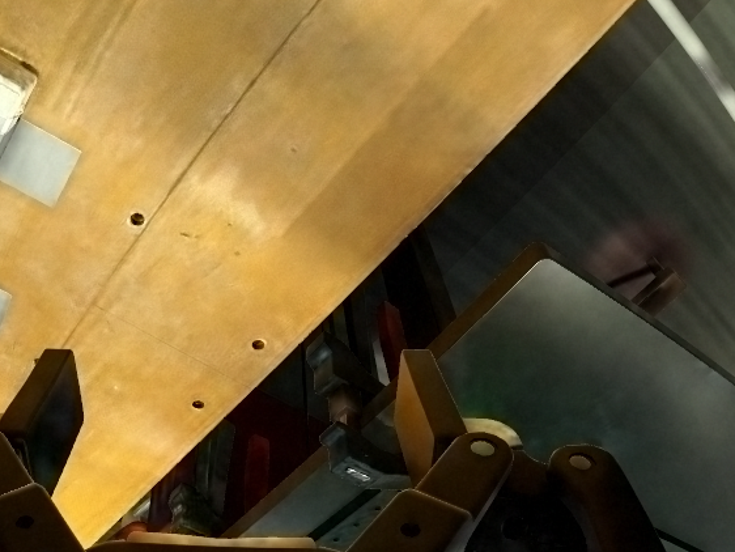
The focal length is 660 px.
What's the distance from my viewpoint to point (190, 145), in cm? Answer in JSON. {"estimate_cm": 38.4}
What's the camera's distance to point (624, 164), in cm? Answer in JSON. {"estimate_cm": 129.3}
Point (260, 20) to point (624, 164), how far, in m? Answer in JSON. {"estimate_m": 1.119}
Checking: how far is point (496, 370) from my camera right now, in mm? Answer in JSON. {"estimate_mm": 419}
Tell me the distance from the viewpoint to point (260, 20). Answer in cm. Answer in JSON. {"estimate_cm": 34.6}
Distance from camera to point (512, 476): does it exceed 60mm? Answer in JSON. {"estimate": true}
